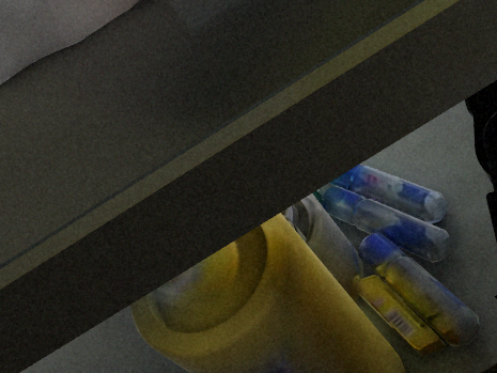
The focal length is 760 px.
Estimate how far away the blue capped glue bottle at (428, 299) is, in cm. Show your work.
Actual span ≈ 13.4 cm
Endpoints: (362, 241), (473, 338)
Span in the image = √((473 − 362)² + (338 − 241)²) = 147 px
Distance from the camera = focal length × actual span / span in the image = 760 × 13.4 / 147 = 69.3 cm
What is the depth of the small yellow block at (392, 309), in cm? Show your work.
Actual span ≈ 9.5 cm
Endpoints: (361, 277), (434, 351)
Span in the image = √((434 − 361)² + (351 − 277)²) = 104 px
Distance from the camera = focal length × actual span / span in the image = 760 × 9.5 / 104 = 69.4 cm
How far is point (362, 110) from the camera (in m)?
0.30
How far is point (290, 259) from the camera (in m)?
0.47
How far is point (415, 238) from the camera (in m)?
0.69
